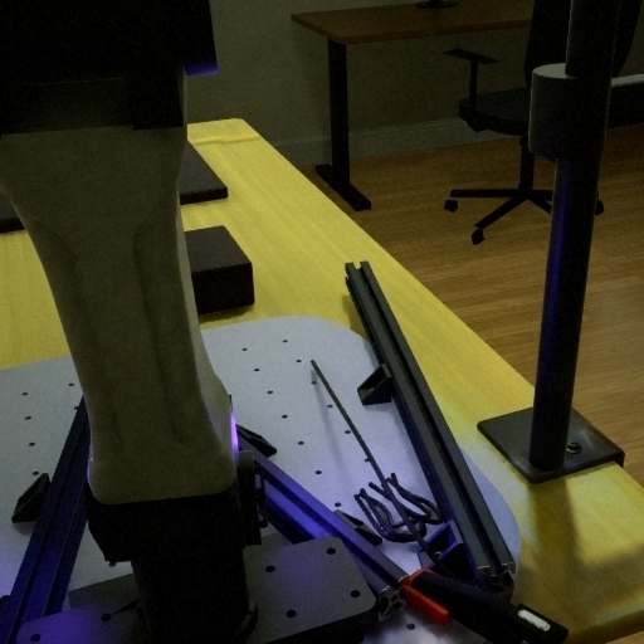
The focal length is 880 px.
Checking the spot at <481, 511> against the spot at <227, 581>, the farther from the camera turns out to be the spot at <481, 511>.
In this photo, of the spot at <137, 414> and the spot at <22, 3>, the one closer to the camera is the spot at <22, 3>.
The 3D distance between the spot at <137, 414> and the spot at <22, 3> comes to 17.3 cm.
